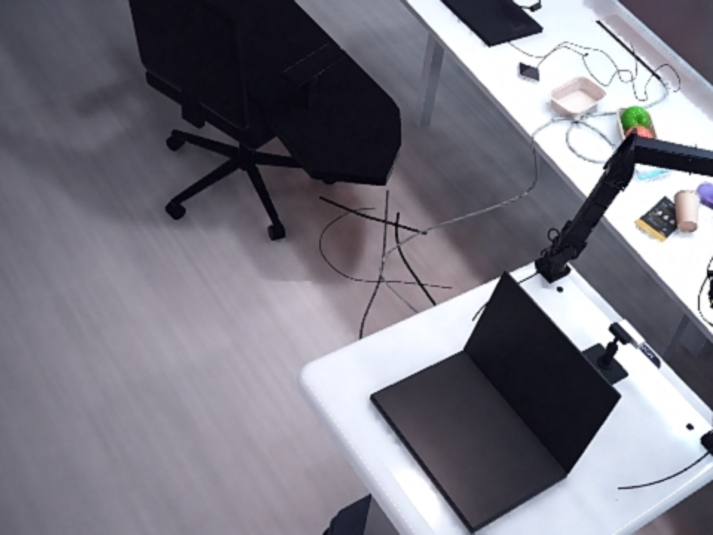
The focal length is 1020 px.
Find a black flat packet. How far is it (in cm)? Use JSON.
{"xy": [664, 211], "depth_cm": 279.1}
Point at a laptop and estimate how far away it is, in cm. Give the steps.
Position in the image: (484, 407)
Edge pixels: (426, 474), (571, 340)
Span in the image = sqrt((571 - 426)^2 + (474 - 340)^2) = 197 px
Actual span ≈ 40.8 cm
Depth = focal length * actual span / span in the image = 1020 * 40.8 / 197 = 211.2 cm
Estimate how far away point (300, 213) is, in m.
3.62
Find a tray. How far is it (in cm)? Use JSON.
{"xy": [574, 101], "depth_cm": 306.9}
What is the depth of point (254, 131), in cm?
313.5
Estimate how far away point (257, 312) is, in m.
3.28
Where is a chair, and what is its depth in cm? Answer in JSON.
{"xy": [284, 58], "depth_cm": 334.4}
